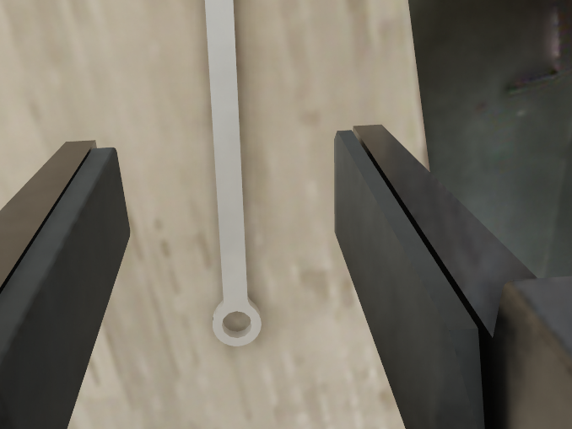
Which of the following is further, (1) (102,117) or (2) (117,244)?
(1) (102,117)

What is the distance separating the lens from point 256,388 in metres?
0.173

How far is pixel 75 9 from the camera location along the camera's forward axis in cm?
13.1

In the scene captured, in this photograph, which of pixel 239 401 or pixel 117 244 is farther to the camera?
pixel 239 401

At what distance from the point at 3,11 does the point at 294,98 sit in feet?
0.260

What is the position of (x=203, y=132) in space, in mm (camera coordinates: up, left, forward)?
(23, 23, 145)

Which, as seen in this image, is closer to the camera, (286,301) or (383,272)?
(383,272)

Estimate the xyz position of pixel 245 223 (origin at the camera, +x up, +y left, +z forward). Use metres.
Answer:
(-0.003, 0.012, 0.154)

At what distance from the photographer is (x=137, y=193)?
0.487 feet

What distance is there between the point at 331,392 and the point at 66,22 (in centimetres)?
13.8

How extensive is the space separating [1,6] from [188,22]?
0.048 m

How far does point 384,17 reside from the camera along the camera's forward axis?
139 millimetres

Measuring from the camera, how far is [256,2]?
0.442 ft

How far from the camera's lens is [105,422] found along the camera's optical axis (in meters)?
0.172

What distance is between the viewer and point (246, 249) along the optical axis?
0.157 metres

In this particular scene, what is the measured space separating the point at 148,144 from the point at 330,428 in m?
0.112

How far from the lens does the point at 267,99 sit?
143mm
